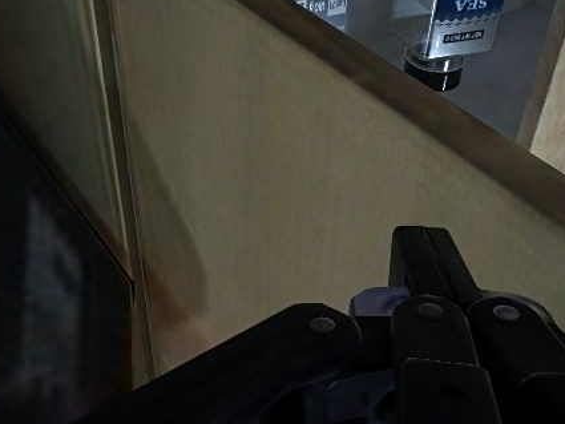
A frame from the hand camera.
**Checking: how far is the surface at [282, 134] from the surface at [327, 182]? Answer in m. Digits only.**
0.029

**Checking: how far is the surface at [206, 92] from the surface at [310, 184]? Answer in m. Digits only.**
0.074

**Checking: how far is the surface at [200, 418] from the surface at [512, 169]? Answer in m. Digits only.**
0.137

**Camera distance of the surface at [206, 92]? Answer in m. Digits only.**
0.323

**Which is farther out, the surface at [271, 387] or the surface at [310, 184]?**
surface at [310, 184]

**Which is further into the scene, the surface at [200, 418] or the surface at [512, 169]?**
surface at [512, 169]

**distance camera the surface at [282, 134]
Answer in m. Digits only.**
0.283

